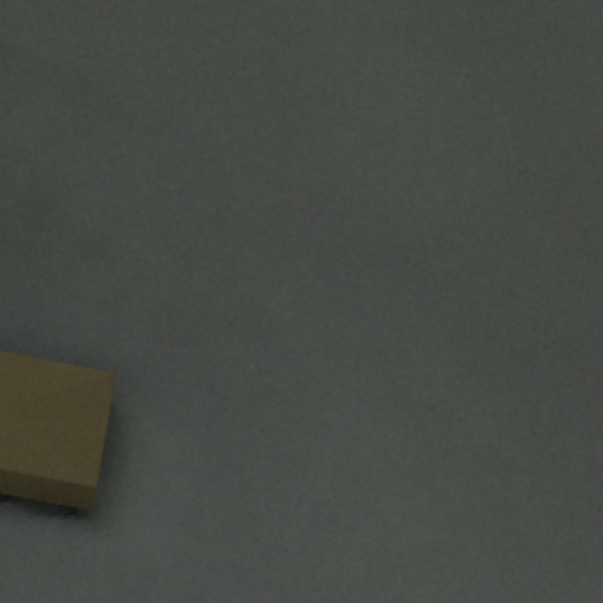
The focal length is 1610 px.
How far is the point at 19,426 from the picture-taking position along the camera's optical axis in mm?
562

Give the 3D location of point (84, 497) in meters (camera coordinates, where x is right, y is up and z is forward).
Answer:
(-0.076, -0.069, 0.559)

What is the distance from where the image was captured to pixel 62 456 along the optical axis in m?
0.558

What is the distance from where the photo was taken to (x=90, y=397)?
57.6cm

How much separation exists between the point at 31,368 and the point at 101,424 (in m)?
0.033

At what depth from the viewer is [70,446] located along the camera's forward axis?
1.841 feet

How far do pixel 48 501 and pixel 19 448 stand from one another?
0.023 metres

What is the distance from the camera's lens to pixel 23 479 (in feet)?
1.815

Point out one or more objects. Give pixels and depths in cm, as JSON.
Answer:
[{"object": "tan eraser", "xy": [7, 395], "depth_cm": 56.8}]

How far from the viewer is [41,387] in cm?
57.4

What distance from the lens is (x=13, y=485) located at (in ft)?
1.827

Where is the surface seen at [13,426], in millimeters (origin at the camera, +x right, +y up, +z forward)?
(-102, -44, 561)

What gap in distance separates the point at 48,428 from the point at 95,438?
0.056ft

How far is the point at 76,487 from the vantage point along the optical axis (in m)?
0.555
